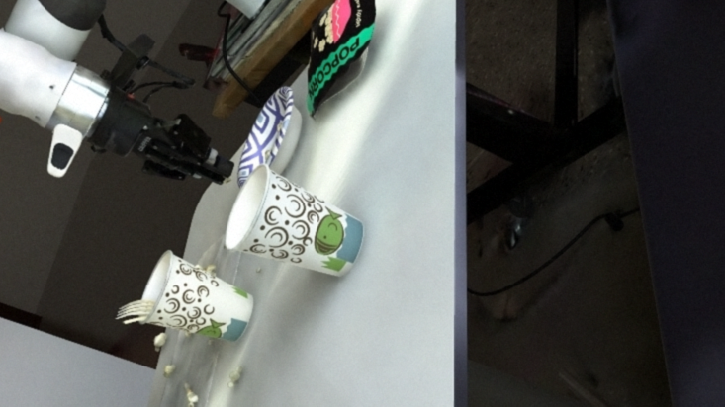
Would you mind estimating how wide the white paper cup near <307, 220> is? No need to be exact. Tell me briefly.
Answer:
roughly 7 cm
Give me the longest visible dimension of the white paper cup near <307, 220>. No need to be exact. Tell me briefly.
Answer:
Somewhere around 13 cm.
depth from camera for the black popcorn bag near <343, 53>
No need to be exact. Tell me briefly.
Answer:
108 cm or so.
